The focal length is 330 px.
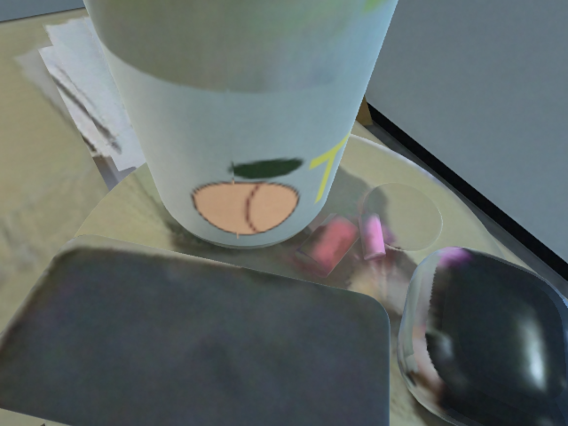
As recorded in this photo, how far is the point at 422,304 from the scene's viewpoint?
107 mm

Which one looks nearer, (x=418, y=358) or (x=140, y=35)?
(x=140, y=35)

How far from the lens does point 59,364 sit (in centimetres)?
8.4

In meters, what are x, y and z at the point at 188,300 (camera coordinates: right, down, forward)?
(-0.028, 0.026, 0.097)

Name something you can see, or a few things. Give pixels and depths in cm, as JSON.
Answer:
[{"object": "small pink cylinder", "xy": [367, 240], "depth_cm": 13.5}]

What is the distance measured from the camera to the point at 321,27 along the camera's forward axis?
0.209 ft

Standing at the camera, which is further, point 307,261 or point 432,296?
point 307,261

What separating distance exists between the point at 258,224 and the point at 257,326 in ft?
0.12

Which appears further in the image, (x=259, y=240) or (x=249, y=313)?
(x=259, y=240)

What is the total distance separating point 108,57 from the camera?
81 millimetres

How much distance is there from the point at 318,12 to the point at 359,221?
9.5 centimetres

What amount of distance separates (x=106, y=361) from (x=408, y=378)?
87 millimetres

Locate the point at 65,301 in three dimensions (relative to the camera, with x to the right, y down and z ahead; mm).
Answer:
(-62, 25, 94)

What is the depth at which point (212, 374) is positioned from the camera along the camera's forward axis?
0.283ft

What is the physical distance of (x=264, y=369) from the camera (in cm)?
8.8

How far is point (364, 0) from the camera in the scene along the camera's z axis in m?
0.06

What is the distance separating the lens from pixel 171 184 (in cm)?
10.8

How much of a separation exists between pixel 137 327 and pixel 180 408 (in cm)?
2.5
